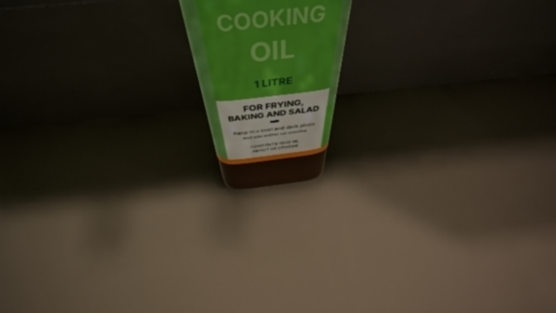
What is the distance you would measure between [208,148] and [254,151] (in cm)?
7.4

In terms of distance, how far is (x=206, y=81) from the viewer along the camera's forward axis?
0.176 m

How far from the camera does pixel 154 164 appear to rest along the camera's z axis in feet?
0.904

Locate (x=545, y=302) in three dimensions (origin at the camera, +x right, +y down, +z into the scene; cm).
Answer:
(15.6, 8.5, 21.6)

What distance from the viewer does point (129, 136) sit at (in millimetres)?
291

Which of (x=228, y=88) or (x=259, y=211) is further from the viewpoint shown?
(x=259, y=211)

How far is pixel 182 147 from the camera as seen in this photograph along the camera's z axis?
0.934ft

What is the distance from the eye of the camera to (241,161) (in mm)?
228

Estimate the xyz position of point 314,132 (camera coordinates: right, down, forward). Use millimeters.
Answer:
(22, -14, 217)

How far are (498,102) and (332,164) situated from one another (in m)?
0.157

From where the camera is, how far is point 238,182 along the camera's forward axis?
0.248 meters

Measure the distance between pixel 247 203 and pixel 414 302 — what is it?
4.77 inches

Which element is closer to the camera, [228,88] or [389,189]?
[228,88]

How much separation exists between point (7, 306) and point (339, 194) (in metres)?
0.215

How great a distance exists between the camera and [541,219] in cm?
24.7

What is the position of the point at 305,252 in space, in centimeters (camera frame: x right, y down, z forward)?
(1.7, 6.1, 23.5)

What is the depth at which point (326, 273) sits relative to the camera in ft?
0.745

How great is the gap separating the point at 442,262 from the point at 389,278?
36 mm

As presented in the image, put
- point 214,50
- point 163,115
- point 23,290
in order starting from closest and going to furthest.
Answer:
point 214,50 < point 23,290 < point 163,115

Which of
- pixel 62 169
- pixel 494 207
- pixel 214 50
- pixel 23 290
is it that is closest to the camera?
pixel 214 50

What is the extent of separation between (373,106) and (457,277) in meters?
0.145

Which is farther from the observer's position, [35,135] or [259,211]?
[35,135]

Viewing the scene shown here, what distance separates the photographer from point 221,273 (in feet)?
0.747
